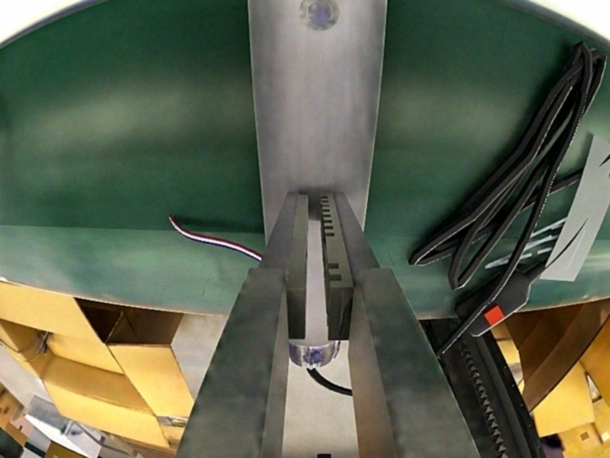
more remote of the spot at (360, 205) and the spot at (460, 194):
the spot at (460, 194)
measured depth of the spot at (388, 102):
5 in
range to the spot at (77, 281):
8 in
the spot at (585, 402) depth from viewpoint:
20 in
the spot at (595, 87) / the spot at (585, 402) distance:
39 in
camera depth of the spot at (401, 134):
5 in
the spot at (595, 87) depth from viewpoint:
4 in
point-to-point distance the spot at (388, 102)–the spot at (360, 205):
2 in
